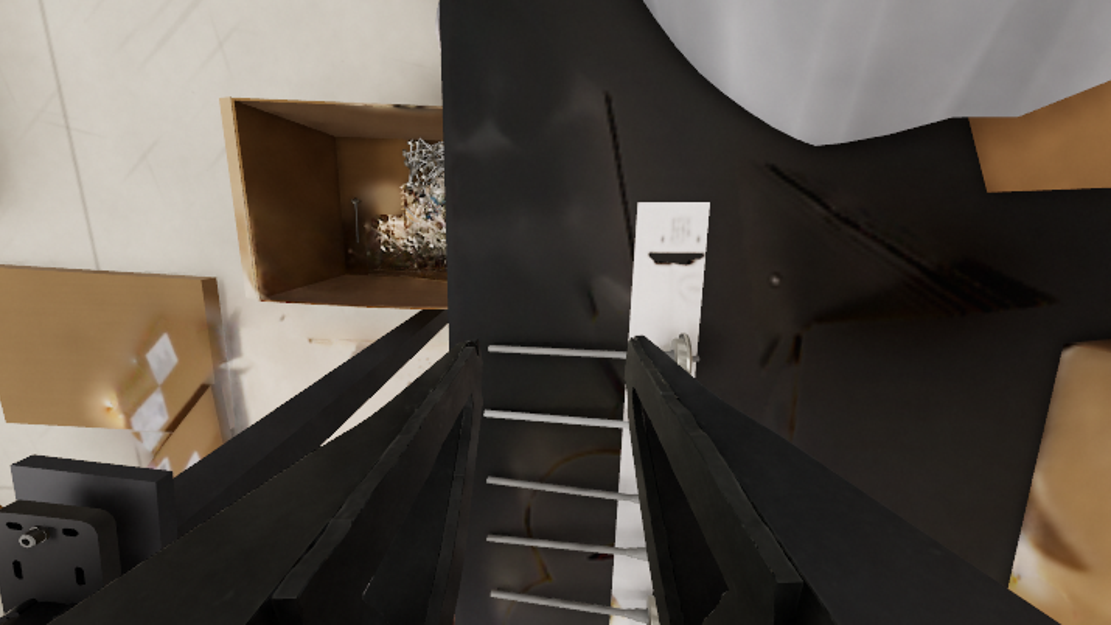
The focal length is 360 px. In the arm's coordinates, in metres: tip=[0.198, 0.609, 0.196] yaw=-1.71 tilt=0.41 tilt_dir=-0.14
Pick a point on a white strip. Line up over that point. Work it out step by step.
White strip: at (653, 313)
Going straight down, the gripper lands at: (556, 274)
Offset right in the picture ≈ 0.064 m
Offset up in the picture ≈ -0.027 m
Picture right, in the arm's axes = (cos(yaw), sin(yaw)) = (cos(-1.71), sin(-1.71)) = (-0.139, -0.990)
Picture up, in the arm's axes = (-sin(yaw), cos(yaw)) = (0.990, -0.139)
Move = offset right × picture right + offset up × picture up = 0.064 × (-0.139, -0.990) + (-0.027) × (0.990, -0.139) = (-0.036, -0.060) m
Target = tip + move = (0.198, 0.609) + (-0.036, -0.060) = (0.162, 0.549) m
Distance to move = √((-0.036)² + (-0.060)²) = 0.070 m
Lined up to begin with (within 0.02 m)? 0.070 ≥ 0.02, so no
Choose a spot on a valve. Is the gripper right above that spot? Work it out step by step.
Valve: at (637, 616)
Going straight down, the gripper lands at: (556, 274)
Offset right in the picture ≈ 0.055 m
Offset up in the picture ≈ -0.256 m
Picture right, in the arm's axes = (cos(yaw), sin(yaw)) = (cos(-1.71), sin(-1.71)) = (-0.139, -0.990)
Picture up, in the arm's axes = (-sin(yaw), cos(yaw)) = (0.990, -0.139)
Move = offset right × picture right + offset up × picture up = 0.055 × (-0.139, -0.990) + (-0.256) × (0.990, -0.139) = (-0.261, -0.019) m
Target = tip + move = (0.198, 0.609) + (-0.261, -0.019) = (-0.063, 0.590) m
Distance to move = √((-0.261)² + (-0.019)²) = 0.262 m
Lined up (within 0.02 m)? 0.262 ≥ 0.02, so no
